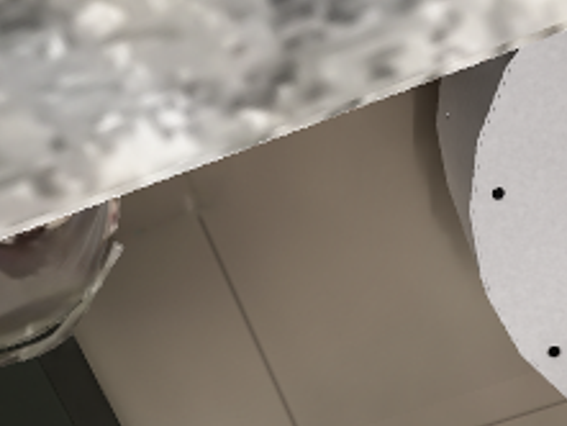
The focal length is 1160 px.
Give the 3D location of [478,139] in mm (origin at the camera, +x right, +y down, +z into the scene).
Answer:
(159, -60, 948)

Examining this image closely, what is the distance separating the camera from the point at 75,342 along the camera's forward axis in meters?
1.320

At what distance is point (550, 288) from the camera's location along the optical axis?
100.3cm

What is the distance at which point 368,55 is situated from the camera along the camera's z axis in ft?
0.524

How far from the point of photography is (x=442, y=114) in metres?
1.135

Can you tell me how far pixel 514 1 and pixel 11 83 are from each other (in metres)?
0.070

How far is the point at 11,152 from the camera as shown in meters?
0.165

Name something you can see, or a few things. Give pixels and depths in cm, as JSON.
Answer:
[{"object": "black rectangular block", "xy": [11, 411], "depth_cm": 122.5}]

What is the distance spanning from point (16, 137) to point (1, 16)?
18 millimetres

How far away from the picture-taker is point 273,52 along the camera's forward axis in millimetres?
159

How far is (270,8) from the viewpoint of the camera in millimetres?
157

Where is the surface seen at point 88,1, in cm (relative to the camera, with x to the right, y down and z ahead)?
(-2.7, -2.9, 15.6)

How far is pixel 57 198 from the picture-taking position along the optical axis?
168 millimetres
